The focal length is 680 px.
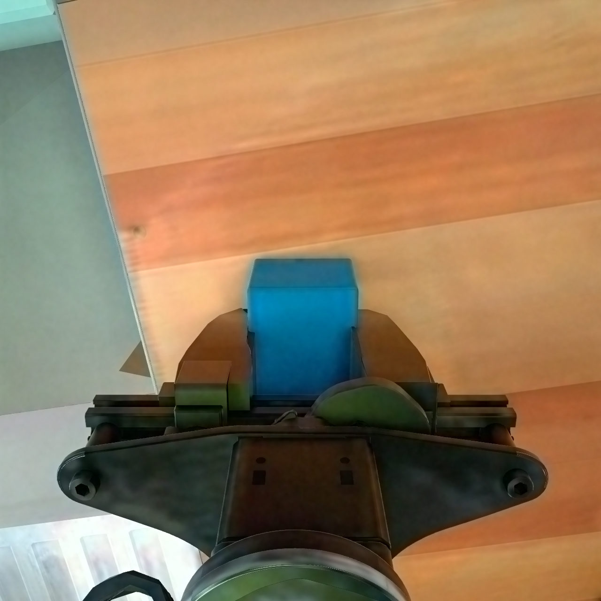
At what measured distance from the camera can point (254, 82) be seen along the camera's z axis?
190 mm

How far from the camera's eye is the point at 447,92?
0.190 m

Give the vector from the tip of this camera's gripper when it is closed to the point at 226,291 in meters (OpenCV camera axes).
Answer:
(-0.024, -0.017, 0.008)

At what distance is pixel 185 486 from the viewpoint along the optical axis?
143mm

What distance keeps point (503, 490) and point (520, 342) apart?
0.269 ft

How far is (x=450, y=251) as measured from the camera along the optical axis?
0.206 m

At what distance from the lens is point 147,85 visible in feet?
0.624

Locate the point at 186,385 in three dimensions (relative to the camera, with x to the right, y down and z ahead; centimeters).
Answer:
(-2.6, 1.9, 15.3)

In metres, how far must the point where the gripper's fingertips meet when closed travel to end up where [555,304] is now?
0.080

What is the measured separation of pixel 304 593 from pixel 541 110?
15.1 cm

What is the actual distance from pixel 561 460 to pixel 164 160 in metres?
0.163

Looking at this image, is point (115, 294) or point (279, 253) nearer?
point (279, 253)

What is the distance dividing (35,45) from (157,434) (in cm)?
19.0

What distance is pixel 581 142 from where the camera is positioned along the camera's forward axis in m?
0.195

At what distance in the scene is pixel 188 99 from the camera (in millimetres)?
192

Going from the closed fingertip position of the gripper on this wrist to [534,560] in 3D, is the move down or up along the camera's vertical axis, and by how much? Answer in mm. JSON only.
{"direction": "down", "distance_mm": 80}

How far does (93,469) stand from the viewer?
141mm

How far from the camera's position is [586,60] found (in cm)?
18.7

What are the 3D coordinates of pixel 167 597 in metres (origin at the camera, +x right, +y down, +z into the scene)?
(-0.023, 0.052, 0.118)

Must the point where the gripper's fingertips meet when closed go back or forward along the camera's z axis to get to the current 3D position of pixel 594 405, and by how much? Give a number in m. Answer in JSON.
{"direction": "forward", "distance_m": 0.020}

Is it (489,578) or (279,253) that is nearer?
(279,253)

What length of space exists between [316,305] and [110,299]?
15.9 cm

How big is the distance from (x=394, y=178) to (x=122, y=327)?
16.7 cm

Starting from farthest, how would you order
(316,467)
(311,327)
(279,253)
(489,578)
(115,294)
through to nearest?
(115,294) → (489,578) → (279,253) → (311,327) → (316,467)

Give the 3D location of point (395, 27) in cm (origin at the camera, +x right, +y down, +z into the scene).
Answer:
(2.6, -7.4, 18.5)

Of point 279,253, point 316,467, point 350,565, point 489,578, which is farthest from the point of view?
point 489,578

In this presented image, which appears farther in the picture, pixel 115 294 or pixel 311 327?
pixel 115 294
